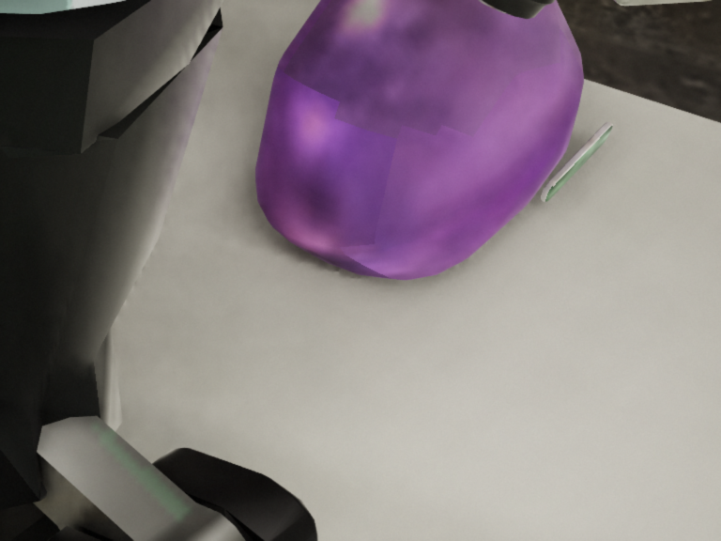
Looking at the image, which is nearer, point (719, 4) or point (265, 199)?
point (265, 199)

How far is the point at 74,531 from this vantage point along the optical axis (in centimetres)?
15.6

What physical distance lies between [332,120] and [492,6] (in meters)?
0.09

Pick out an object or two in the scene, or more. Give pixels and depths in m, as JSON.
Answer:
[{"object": "purple fruit", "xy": [458, 134], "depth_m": 0.271}]

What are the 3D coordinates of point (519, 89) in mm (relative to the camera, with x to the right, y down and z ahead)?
(32, -37, 276)

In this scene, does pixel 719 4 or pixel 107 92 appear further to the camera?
pixel 719 4

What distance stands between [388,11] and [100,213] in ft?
0.47

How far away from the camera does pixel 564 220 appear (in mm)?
323

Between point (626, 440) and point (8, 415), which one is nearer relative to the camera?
point (8, 415)

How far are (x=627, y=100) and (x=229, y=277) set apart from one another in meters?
0.11

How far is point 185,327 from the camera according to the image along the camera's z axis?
0.990 feet

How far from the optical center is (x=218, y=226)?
0.32m

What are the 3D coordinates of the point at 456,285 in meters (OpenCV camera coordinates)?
(0.022, 0.004, 0.312)

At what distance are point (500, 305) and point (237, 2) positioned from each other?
0.11 m

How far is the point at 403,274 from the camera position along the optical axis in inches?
11.72

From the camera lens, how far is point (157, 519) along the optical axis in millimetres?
155

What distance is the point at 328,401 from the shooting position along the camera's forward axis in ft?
0.97

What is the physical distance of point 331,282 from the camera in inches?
12.20
